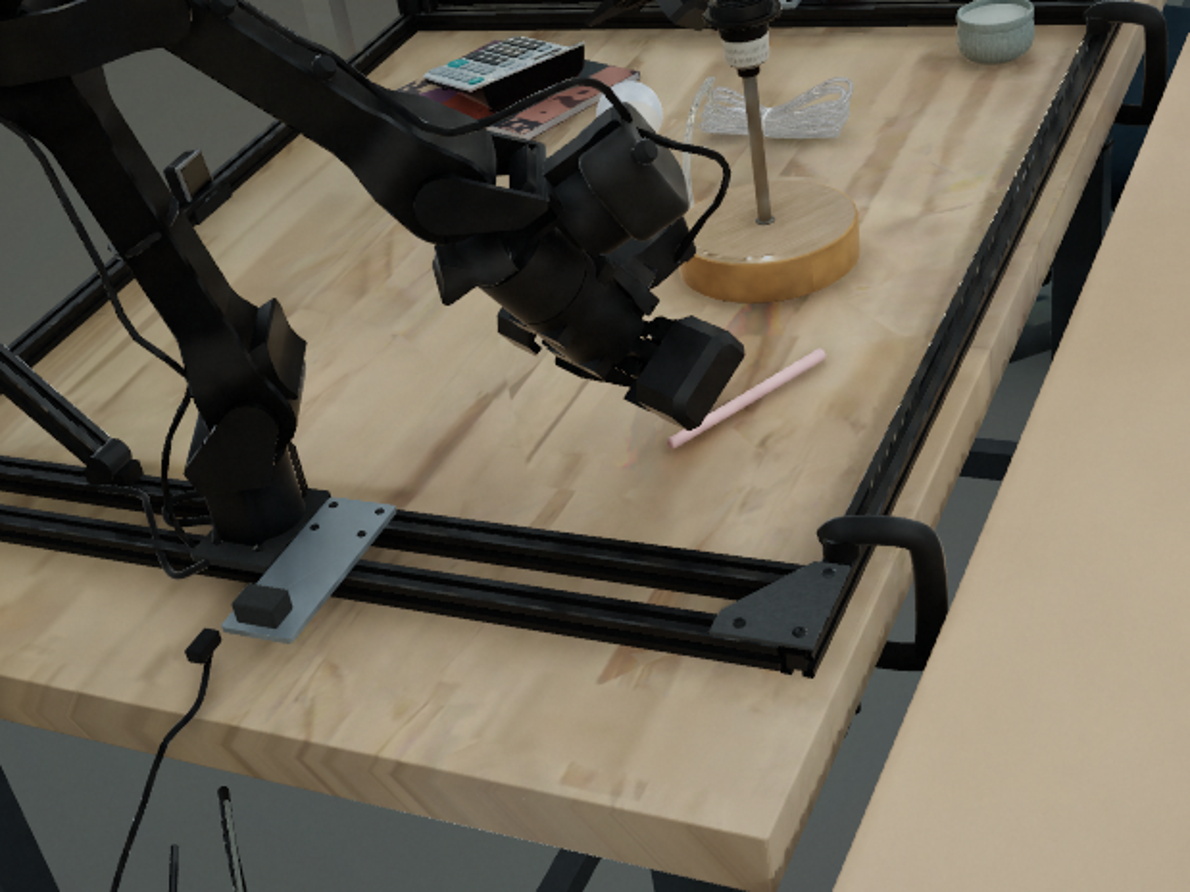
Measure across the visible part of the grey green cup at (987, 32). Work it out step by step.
Real size ≈ 6.8 cm
Edges: (955, 32), (1034, 32)
Size in pixels = 1034 - 955 = 79 px
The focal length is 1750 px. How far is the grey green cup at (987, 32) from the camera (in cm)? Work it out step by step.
Distance from the camera = focal length * real size / size in pixels = 1750 * 6.8 / 79 = 150.6 cm
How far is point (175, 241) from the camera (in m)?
1.02
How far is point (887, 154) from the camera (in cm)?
147.3
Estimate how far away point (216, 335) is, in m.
1.06
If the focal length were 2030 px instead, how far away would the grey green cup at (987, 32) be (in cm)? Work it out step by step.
Distance from the camera = focal length * real size / size in pixels = 2030 * 6.8 / 79 = 174.7 cm
